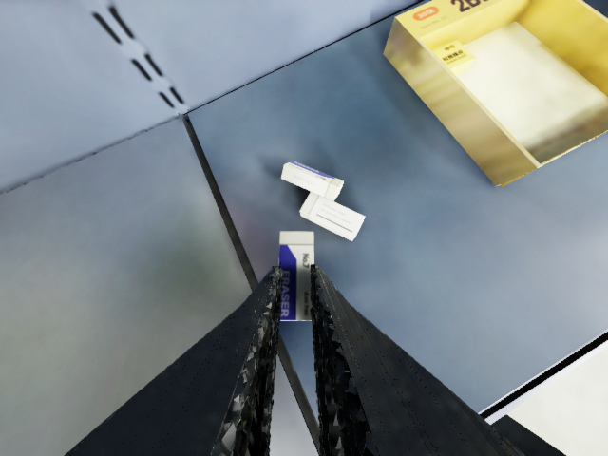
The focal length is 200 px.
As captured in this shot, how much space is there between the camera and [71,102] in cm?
14.5

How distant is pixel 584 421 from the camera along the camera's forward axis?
780mm

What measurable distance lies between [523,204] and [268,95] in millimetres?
217

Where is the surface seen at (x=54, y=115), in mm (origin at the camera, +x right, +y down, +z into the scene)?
(-181, -82, 147)

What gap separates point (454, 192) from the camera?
0.148 m

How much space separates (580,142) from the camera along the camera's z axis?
15.0 cm

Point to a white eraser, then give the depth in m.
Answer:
[311, 180], 0.138 m

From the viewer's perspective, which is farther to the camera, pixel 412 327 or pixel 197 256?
pixel 197 256

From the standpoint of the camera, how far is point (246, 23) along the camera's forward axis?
0.154 metres

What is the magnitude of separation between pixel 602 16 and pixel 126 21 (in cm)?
32.8

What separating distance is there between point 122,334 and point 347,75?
26.9 centimetres

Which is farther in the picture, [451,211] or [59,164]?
[59,164]

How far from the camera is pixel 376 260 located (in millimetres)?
139

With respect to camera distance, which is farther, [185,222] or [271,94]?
[271,94]

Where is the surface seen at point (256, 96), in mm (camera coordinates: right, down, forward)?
(-43, -119, 183)

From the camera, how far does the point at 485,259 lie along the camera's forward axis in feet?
0.441

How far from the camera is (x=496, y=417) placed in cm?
12.3

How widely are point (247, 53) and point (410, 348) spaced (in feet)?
0.830
